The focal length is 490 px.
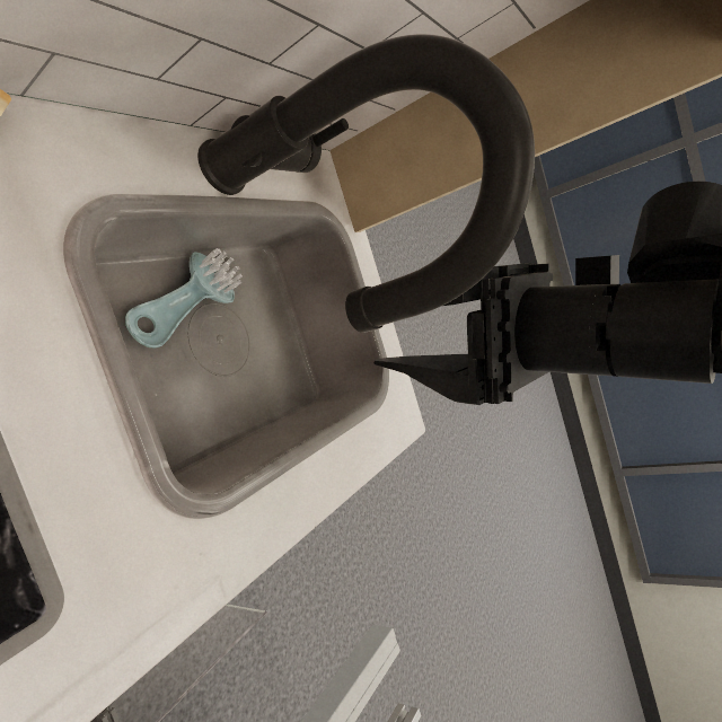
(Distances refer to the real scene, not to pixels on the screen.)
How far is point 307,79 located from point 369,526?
127.9 centimetres

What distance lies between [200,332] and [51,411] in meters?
0.156

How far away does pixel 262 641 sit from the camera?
1040 mm

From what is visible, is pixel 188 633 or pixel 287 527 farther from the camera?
pixel 287 527

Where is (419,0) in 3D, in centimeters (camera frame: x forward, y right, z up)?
(25.7, 3.0, 18.9)

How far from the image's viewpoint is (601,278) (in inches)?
14.48

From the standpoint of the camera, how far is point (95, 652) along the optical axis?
214 mm

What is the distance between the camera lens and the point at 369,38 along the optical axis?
27.8 cm

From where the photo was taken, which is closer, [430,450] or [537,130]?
[537,130]

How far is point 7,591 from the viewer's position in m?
0.190

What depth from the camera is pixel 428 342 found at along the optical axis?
1913mm

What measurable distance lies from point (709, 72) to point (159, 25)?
1.005 feet

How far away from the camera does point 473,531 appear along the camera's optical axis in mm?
1911

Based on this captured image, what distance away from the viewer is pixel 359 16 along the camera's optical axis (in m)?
0.254

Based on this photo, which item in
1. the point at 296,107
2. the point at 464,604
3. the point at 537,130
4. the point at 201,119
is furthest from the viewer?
the point at 464,604

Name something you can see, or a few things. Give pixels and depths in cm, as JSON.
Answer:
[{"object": "tap lever", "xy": [339, 130], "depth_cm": 31.9}, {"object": "light blue brush", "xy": [161, 309], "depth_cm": 34.2}]

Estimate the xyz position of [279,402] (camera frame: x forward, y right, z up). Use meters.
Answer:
(0.418, -0.070, -0.035)

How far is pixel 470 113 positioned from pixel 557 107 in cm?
15.0
